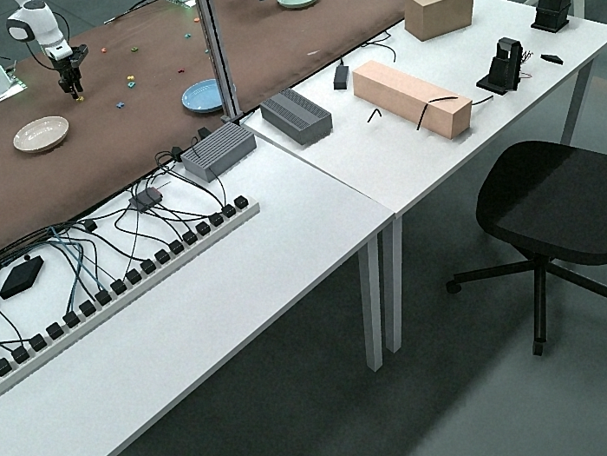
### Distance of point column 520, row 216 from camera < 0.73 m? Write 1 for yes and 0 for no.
0

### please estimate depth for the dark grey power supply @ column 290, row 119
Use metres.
1.7

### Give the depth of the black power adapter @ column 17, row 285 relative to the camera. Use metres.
1.4

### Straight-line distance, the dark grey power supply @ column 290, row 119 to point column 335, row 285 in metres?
0.8

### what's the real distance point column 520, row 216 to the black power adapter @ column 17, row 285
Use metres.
1.5

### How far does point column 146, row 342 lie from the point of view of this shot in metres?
1.3

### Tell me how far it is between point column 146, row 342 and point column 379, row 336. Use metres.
0.8

